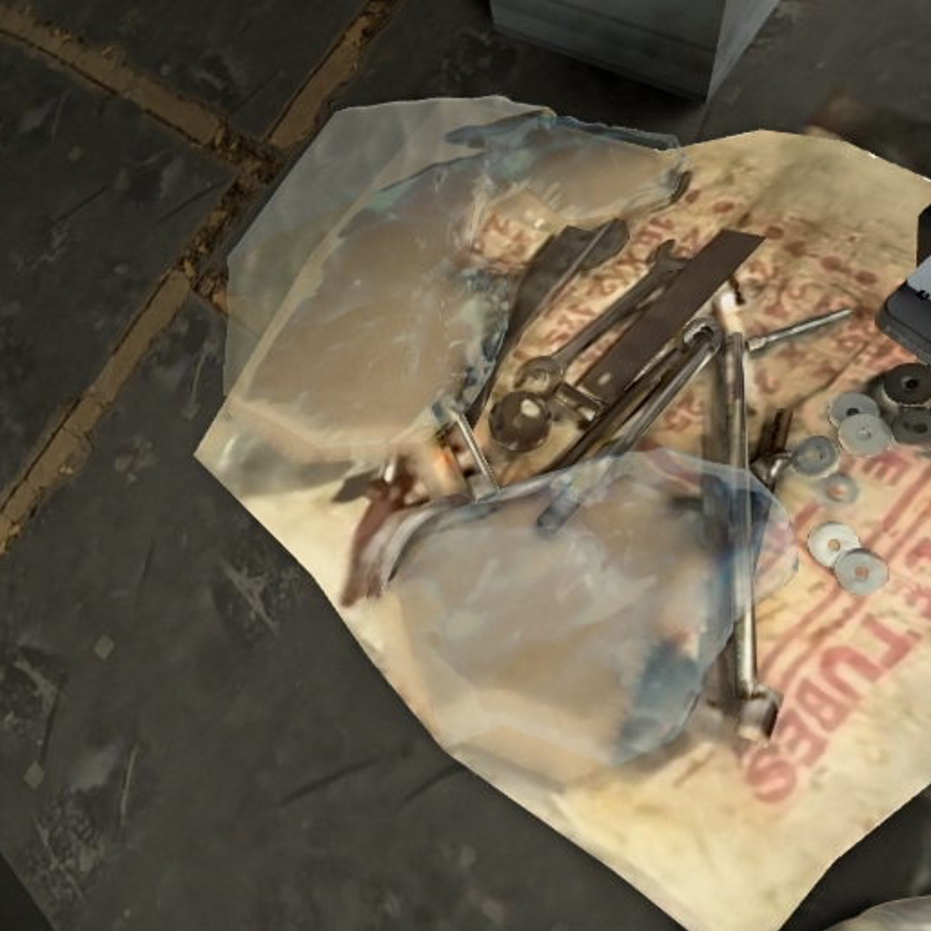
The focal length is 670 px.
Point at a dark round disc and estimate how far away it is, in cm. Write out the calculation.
Location: (529, 432)
Edge pixels: (488, 421), (551, 421)
Apparent size = 551 − 488 = 63 px
Actual size ≈ 4.4 cm
Distance = focal length × actual size / apparent size = 670 × 4.4 / 63 = 46.8 cm
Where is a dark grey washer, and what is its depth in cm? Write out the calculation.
Location: (930, 438)
Edge pixels: (920, 406), (920, 451)
Apparent size = 451 − 406 = 45 px
Actual size ≈ 2.8 cm
Distance = focal length × actual size / apparent size = 670 × 2.8 / 45 = 41.7 cm
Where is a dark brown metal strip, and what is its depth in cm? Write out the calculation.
Location: (714, 254)
Edge pixels: (591, 397), (744, 232)
Apparent size = √((744 − 591)² + (397 − 232)²) = 225 px
Actual size ≈ 15.8 cm
Distance = focal length × actual size / apparent size = 670 × 15.8 / 225 = 47.0 cm
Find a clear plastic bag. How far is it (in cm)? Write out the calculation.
Location: (512, 623)
Edge pixels: (419, 673), (796, 547)
Apparent size = √((796 − 419)² + (673 − 547)²) = 397 px
Actual size ≈ 23.5 cm
Distance = focal length × actual size / apparent size = 670 × 23.5 / 397 = 39.7 cm
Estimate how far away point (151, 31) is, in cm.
73.9
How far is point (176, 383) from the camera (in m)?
0.601
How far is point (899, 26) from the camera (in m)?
0.497
